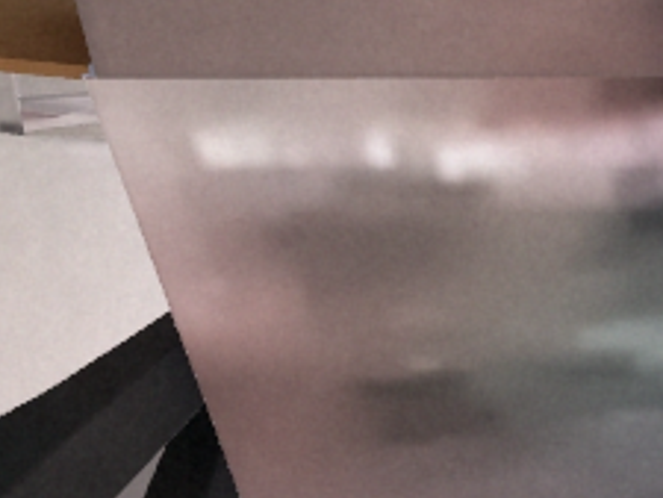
lens-to-point at 287,137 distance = 7.6 centimeters.
the point at 331,266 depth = 8.5 centimeters.
3D distance between the point at 219,384 and the point at 331,266 = 2.1 centimeters.
estimated depth of the point at 95,278 = 30.5 centimeters.
the point at 278,378 minus the point at 652,27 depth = 3.5 centimeters.
distance camera to the point at 511,36 = 6.6 centimeters.
Euclidean the point at 511,36–the point at 287,137 = 2.0 centimeters.
range to the point at 219,384 = 10.0 centimeters.
